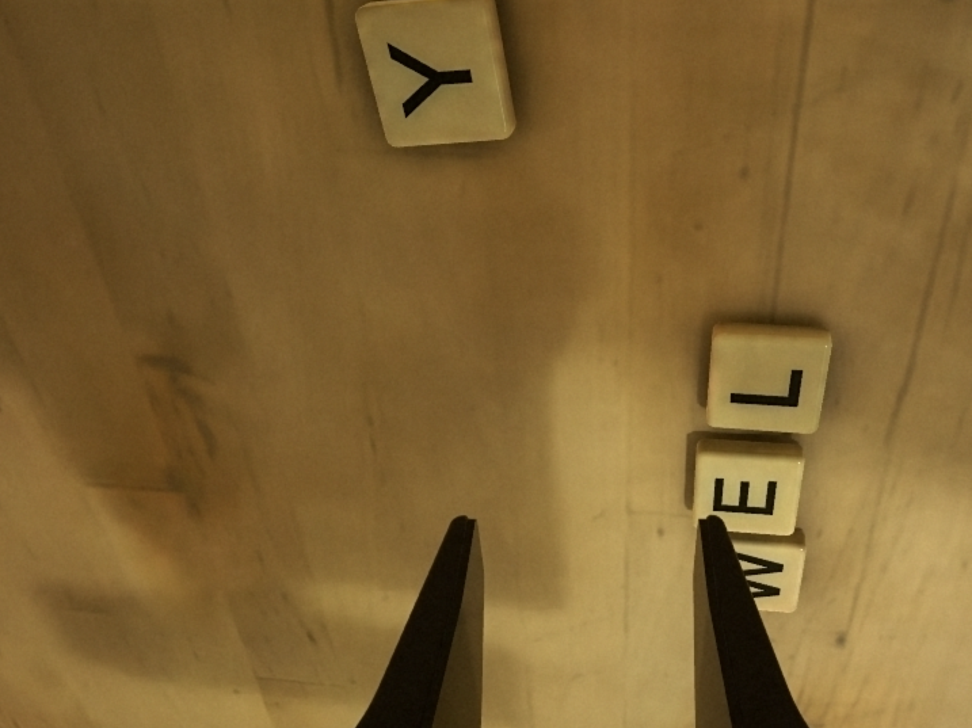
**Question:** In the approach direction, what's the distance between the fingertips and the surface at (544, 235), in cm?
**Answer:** 4.9

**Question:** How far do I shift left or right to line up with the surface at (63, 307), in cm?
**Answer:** 9.7 to the left

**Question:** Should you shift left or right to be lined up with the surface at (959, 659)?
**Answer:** right

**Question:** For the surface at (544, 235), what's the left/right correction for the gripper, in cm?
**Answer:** 0.8 to the left

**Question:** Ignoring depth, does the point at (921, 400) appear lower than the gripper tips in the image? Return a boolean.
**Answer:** false

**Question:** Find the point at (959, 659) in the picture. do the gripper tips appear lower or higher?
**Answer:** higher

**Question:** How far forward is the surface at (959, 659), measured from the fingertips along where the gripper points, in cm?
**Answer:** 3.4

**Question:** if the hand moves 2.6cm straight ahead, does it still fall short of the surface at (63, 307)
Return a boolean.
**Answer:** true

